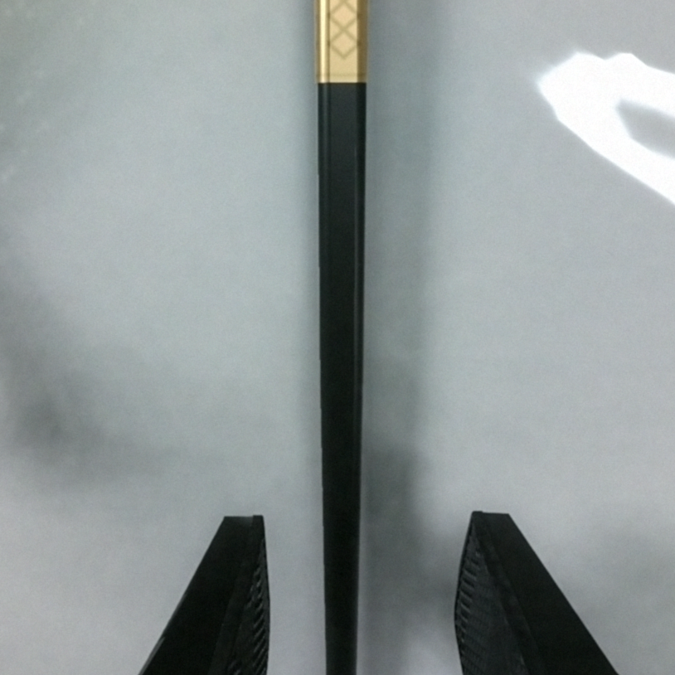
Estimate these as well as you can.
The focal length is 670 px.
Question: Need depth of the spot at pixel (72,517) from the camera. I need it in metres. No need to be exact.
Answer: Approximately 0.12 m.

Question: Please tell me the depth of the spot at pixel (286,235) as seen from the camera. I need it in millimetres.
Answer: Its depth is about 109 mm.

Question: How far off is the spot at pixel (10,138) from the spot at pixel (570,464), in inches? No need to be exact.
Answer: Estimated: 4 in.

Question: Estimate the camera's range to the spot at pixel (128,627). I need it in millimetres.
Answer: Depth: 131 mm.

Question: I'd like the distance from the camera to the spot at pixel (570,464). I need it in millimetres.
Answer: That's 121 mm.

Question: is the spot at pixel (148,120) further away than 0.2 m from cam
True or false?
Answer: False

